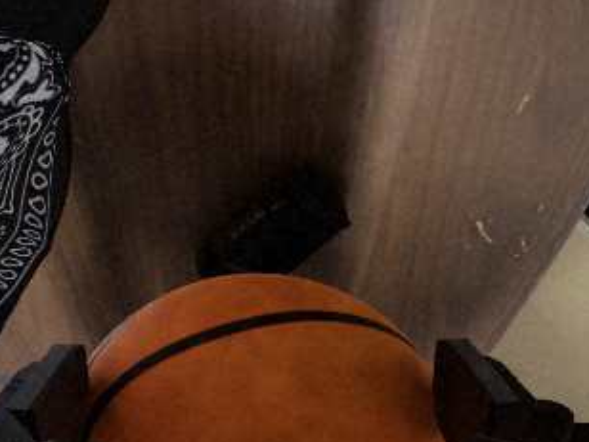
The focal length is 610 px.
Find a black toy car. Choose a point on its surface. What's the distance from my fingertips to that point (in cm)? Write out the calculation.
Where the fingertips would meet: pixel (261, 371), depth ≈ 14.9 cm
Black toy car: pixel (282, 226), depth ≈ 25.1 cm
Ahead = object depth - fingertip depth = 25.1 - 14.9 = 10.2 cm
Right of the fingertips ≈ 0.8 cm
Down from the fingertips ≈ -3.3 cm
Total distance = sqrt(ahead^2 + right^2 + down^2) = sqrt(10.2^2 + 0.8^2 + (-3.3)^2) = 10.8 cm
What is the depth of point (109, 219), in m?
0.28
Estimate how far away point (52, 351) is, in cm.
13.3
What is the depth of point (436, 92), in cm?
22.3
